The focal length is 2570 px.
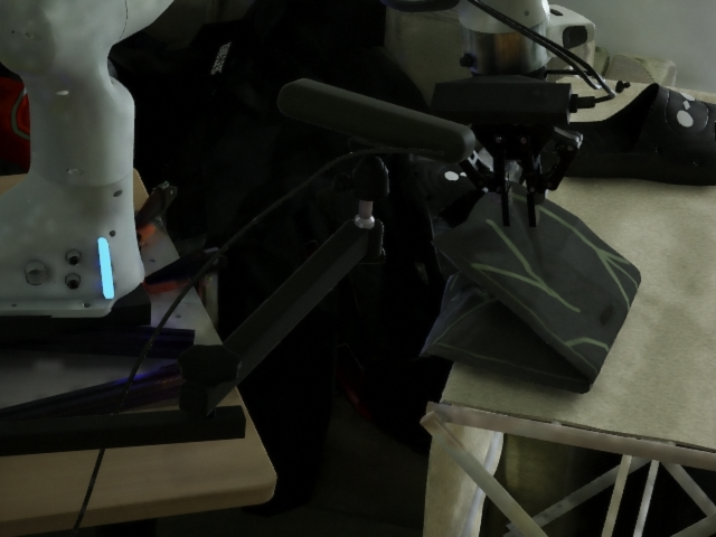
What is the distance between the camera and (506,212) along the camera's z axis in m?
2.584

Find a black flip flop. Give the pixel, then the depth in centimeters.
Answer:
(686,134), 288.7 centimeters

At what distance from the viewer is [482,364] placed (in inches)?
100.50

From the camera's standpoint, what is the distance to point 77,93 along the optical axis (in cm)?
265.6

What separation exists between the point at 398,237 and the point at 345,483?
1.327 feet

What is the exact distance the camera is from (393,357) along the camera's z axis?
352.6cm

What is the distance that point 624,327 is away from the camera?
8.682 feet

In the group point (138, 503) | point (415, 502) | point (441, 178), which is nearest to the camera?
point (138, 503)

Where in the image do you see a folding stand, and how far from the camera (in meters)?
[523,527], 2.522 meters

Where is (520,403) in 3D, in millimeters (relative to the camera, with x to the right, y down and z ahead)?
(160, 132, 2526)

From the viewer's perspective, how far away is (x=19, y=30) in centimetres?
257.3

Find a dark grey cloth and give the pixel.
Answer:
(508, 305)

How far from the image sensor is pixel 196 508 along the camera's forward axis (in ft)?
8.585

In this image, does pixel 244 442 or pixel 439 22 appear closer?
pixel 244 442

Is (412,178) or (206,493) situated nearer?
(206,493)

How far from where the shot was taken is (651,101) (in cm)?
294.2

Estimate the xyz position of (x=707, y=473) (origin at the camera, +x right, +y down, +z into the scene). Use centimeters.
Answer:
(46.0, 27.0, 338.4)

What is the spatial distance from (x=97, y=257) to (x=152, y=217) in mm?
275

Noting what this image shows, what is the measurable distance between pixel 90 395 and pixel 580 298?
1.733ft

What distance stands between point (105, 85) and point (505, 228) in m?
0.442
